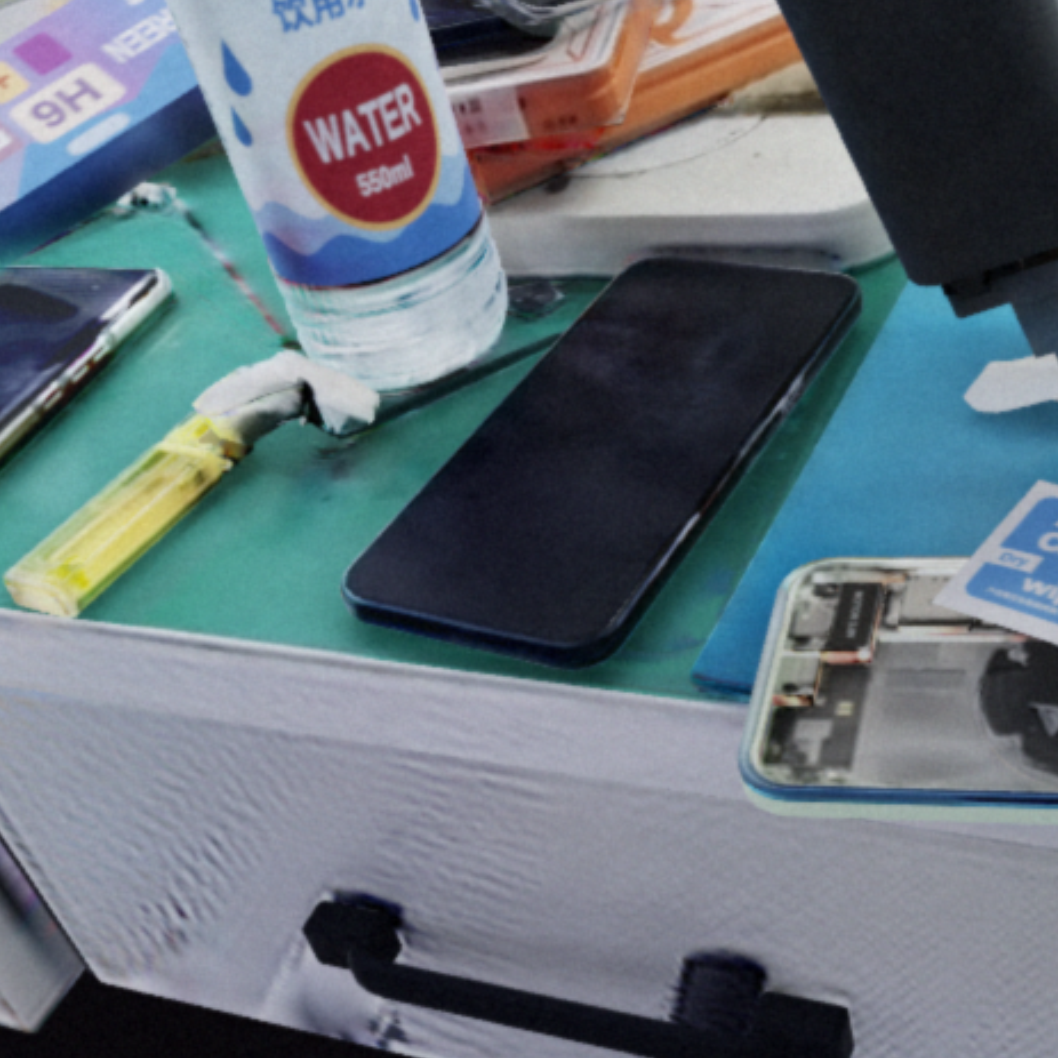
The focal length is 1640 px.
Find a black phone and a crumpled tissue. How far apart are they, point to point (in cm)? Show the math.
Black phone: pixel (638, 444), depth ≈ 42.3 cm
Crumpled tissue: pixel (259, 405), depth ≈ 44.9 cm
Difference across the image ≈ 10.6 cm
Depth difference = 44.9 - 42.3 = 2.6 cm
Distance = √(difference across the image² + depth difference²) = √(10.6² + 2.6²) = 10.9 cm
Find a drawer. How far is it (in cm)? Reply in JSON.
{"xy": [933, 983], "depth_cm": 40.1}
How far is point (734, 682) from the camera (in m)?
0.361
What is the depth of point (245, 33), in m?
0.407
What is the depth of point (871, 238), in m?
0.484
